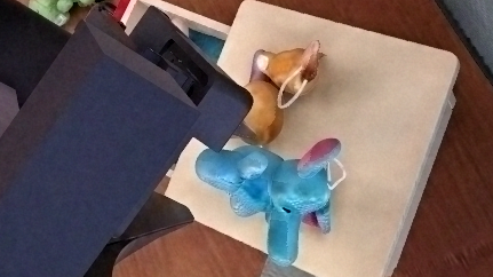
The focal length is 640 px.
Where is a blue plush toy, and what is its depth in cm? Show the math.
Position in the image: (248, 180)
Edges: (269, 151), (277, 264)
Apparent size = sqrt((277 - 269)^2 + (264 - 151)^2) = 113 px
True size: about 6.0 cm
Distance from the camera = focal length * true size / apparent size = 640 * 6.0 / 113 = 34.0 cm
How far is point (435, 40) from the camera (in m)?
0.480
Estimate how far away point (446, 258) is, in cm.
44.2
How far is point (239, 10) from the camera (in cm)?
43.5
